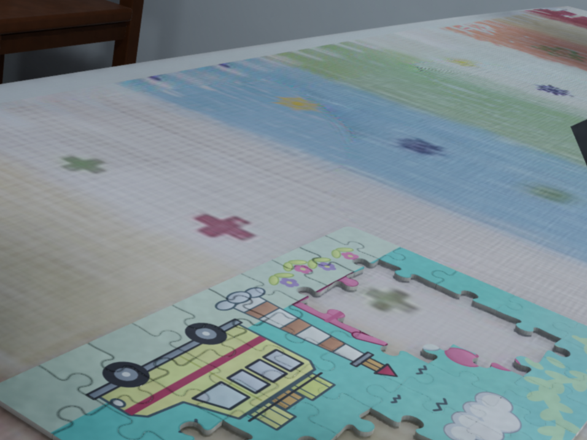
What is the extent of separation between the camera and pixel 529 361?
0.26m

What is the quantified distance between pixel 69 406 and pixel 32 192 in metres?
0.12

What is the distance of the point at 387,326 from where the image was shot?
0.27 meters

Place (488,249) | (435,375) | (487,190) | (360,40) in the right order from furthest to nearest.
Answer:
(360,40), (487,190), (488,249), (435,375)

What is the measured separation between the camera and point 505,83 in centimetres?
58.6

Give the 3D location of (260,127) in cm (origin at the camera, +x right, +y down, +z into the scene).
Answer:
(-1.4, -3.9, 41.7)

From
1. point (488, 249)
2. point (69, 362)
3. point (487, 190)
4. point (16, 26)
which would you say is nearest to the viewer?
point (69, 362)

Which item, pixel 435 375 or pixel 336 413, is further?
pixel 435 375

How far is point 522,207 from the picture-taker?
38.6 cm

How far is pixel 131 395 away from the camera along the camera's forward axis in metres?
0.21

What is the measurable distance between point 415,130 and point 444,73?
136 mm

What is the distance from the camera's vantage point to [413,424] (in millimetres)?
229

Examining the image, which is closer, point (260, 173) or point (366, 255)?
point (366, 255)

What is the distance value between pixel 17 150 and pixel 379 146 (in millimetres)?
155

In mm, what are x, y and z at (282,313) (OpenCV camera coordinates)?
(-3, 25, 263)

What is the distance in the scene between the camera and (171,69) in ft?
1.56

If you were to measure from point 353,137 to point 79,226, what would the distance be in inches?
6.56

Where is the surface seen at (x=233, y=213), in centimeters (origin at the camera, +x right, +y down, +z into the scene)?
(-2.0, -0.2, 32.5)

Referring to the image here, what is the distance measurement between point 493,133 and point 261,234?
0.20 meters

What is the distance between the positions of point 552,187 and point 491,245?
88 millimetres

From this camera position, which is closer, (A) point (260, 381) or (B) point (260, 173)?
(A) point (260, 381)

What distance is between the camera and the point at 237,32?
6.641 ft

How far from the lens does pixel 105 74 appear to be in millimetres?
447
